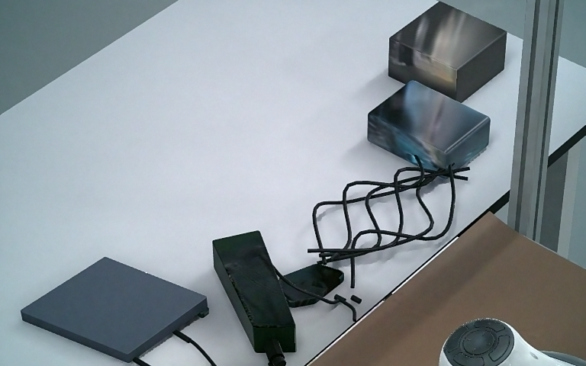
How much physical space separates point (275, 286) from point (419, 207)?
1.062 ft

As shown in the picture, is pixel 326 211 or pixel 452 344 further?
pixel 326 211

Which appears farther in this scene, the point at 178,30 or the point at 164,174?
the point at 178,30

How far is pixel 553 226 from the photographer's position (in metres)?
3.30

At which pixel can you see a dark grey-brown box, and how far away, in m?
(466, 46), 3.093 m

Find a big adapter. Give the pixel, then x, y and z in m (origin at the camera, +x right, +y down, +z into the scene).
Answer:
(265, 332), at (-0.039, 0.209, 2.642)

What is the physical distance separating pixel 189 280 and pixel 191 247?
0.241ft

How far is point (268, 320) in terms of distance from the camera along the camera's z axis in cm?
264.4

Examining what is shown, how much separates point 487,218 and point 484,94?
323 mm

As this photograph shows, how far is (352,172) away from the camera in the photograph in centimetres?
297.4

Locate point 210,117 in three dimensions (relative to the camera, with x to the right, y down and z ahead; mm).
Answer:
(-134, -106, 3083)

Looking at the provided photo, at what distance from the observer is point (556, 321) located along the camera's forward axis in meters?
2.72

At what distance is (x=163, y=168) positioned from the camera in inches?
117.48

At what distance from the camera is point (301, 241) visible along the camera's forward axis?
285.1 centimetres

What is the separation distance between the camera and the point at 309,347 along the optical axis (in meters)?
2.68

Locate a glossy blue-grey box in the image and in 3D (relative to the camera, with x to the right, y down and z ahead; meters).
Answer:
[409, 118], at (0.183, -0.101, 2.980)

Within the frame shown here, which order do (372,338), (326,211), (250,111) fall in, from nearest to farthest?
(372,338)
(326,211)
(250,111)

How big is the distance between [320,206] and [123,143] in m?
0.35

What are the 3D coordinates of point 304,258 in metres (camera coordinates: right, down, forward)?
(0.016, 0.112, 2.822)

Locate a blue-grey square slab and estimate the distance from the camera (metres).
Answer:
(94, 304), 2.714 metres

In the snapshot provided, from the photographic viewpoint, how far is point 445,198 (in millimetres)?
2924
